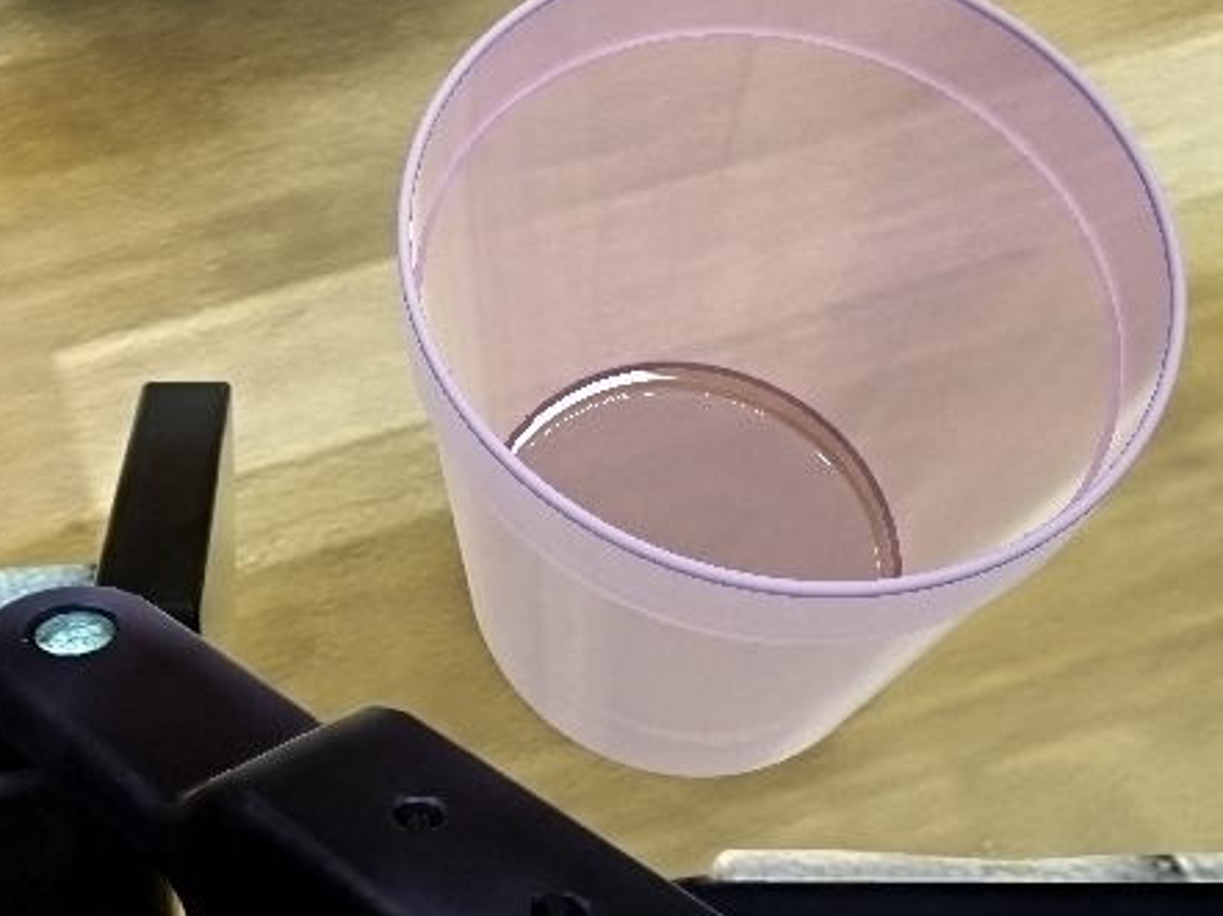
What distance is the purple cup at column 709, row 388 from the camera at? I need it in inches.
approximately 10.3 in

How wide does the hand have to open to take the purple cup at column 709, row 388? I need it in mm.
approximately 79 mm

